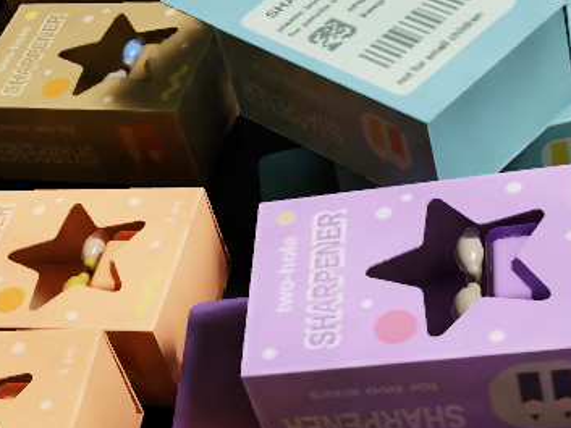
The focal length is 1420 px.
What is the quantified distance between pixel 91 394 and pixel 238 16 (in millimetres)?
123

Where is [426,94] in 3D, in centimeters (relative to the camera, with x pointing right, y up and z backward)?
(3.3, 2.8, -33.9)

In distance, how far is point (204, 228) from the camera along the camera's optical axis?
0.383 m

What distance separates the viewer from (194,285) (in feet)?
1.235

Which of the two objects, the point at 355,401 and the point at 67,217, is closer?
the point at 355,401

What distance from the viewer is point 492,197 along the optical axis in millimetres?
309

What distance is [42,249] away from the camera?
415mm

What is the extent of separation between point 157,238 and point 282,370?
0.093 m

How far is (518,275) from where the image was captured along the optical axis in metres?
0.296

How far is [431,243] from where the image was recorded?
1.084 ft

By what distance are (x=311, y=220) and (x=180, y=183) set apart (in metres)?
0.120

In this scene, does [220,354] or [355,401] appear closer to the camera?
[355,401]

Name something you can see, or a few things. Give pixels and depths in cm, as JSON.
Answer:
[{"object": "purple small box", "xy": [264, 372], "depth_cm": 28.9}, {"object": "tan small box", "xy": [81, 113], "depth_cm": 42.0}, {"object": "tilted blue small box", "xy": [450, 78], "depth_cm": 34.1}]

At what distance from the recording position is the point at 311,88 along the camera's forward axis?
360mm

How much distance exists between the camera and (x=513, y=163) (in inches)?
14.80

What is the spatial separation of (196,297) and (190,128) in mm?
63

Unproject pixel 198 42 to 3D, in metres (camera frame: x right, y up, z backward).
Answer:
(-0.026, 0.052, -0.429)
